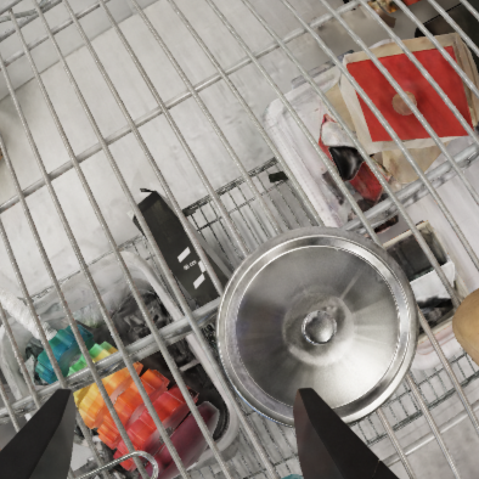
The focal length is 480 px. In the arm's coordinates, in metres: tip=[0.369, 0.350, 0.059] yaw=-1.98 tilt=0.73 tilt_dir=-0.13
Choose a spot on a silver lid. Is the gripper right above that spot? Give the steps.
Silver lid: pixel (294, 315)
Spot straight below the gripper: (231, 376)
Gap right in the image ≈ 0.031 m
Gap up in the image ≈ 0.029 m
Image right, in the arm's axes = (cos(yaw), sin(yaw)) = (cos(-1.98), sin(-1.98)) = (-0.398, -0.917)
Image up, in the arm's axes = (-sin(yaw), cos(yaw)) = (0.917, -0.398)
Move = gap right * image right + gap up * image up = 0.031 * (-0.398, -0.917) + 0.029 * (0.917, -0.398) = (0.014, -0.040) m
Goal = tip + move = (0.369, 0.350) + (0.014, -0.040) = (0.383, 0.310) m
Distance to move = sqrt(0.014^2 + (-0.040)^2) = 0.042 m
Lined up (within 0.02 m)? 0.042 >= 0.02, so no
